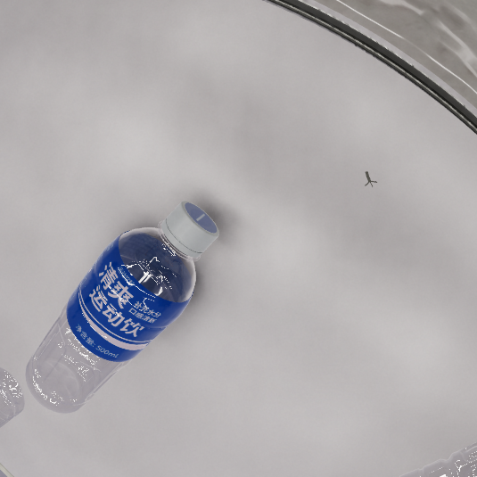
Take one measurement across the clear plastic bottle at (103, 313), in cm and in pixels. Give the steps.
Physical size ≈ 6.2 cm
Edge pixels: (76, 286), (141, 351)
Apparent size = √((141 − 76)² + (351 − 286)²) = 92 px
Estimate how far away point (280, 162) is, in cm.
21.1
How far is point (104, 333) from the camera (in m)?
0.205
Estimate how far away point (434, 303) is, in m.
0.204
